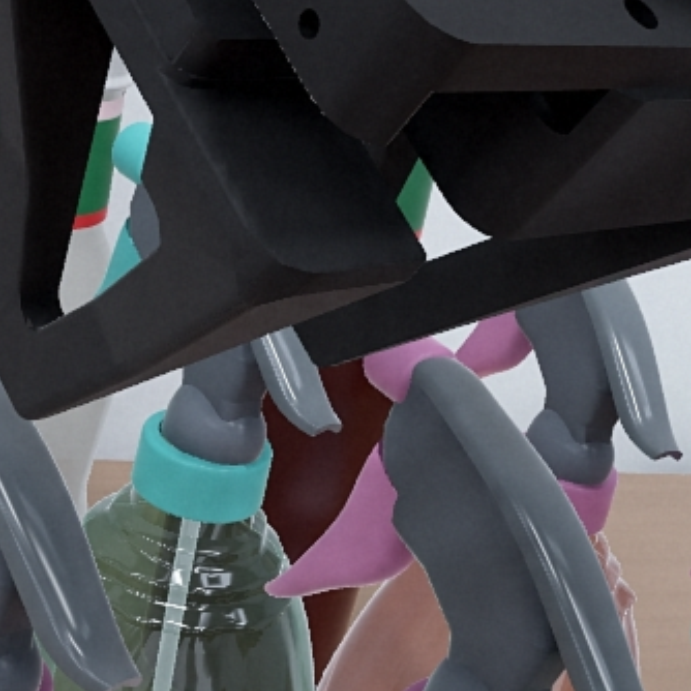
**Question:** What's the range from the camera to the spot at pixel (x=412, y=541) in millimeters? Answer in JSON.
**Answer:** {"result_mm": 296}

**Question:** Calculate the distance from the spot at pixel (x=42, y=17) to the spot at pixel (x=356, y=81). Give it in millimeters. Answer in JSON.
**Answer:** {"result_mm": 63}

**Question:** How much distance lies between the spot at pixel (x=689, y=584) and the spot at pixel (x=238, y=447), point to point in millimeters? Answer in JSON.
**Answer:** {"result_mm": 348}

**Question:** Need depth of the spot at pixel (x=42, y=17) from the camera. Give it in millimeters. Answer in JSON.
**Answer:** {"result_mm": 184}

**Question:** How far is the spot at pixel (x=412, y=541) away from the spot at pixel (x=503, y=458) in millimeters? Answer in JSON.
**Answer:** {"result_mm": 28}

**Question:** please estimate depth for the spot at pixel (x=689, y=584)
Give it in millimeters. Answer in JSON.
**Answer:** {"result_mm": 657}

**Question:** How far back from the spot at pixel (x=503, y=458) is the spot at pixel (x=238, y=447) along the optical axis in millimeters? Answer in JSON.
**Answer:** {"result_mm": 80}

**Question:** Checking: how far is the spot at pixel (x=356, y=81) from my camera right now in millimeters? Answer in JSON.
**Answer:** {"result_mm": 133}

